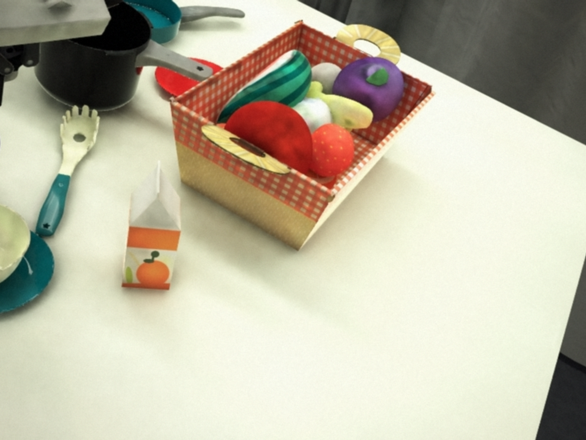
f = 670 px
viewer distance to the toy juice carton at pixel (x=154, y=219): 0.517 m
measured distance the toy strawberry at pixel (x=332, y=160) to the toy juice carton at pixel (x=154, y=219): 0.200 m
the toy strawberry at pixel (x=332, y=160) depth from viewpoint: 0.645 m
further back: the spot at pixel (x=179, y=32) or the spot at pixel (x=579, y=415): The spot at pixel (x=579, y=415)
